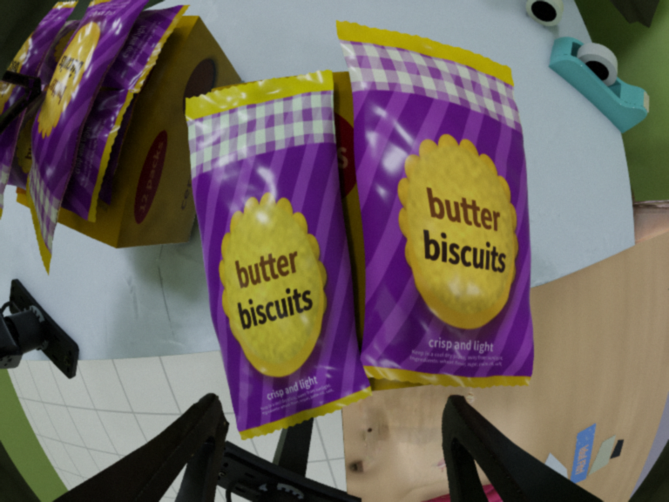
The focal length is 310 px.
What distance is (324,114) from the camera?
13.2 centimetres

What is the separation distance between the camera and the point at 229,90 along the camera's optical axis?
0.133 m

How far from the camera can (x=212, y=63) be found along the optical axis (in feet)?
0.756

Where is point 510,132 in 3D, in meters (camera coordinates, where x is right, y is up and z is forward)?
(0.086, 0.058, 0.126)

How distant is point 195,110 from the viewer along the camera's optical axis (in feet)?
0.439

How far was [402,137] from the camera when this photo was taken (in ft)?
0.402

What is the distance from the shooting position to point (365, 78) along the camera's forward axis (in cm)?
13.0

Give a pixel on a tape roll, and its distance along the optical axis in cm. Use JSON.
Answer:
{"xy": [598, 62], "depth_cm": 23.6}

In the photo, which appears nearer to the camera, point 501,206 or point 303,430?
point 501,206

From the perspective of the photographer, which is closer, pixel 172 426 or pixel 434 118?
pixel 172 426

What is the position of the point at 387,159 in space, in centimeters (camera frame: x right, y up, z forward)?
(2.2, 3.9, 12.5)

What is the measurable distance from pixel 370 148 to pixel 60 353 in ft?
1.692

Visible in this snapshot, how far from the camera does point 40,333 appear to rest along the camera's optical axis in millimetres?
303

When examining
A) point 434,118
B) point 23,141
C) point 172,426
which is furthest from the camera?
point 23,141

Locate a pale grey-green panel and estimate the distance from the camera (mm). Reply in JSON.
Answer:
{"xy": [597, 464], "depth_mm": 335}

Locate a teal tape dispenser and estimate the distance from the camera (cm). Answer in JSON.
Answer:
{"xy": [627, 104], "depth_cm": 25.0}

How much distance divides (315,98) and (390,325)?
0.362 ft

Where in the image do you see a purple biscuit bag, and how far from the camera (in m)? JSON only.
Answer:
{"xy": [287, 274], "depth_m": 0.125}

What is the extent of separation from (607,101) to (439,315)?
1.409 feet

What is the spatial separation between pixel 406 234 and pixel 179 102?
0.696 feet

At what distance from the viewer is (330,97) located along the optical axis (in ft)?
0.438
